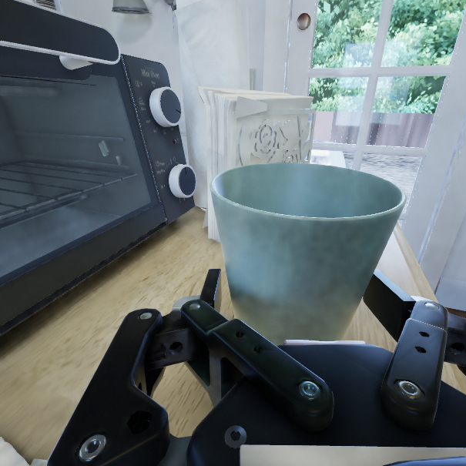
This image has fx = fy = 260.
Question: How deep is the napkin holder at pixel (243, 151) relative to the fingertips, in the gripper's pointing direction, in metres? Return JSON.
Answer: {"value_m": 0.131}

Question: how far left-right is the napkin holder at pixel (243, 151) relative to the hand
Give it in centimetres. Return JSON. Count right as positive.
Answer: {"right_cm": -2.9}

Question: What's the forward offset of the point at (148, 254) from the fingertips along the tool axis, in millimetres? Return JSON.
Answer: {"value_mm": 131}

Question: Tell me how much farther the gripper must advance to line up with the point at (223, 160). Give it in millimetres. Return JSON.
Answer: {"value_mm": 127}

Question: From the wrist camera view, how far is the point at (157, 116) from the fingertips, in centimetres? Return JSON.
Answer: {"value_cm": 23.0}

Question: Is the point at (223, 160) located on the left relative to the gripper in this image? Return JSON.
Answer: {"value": true}

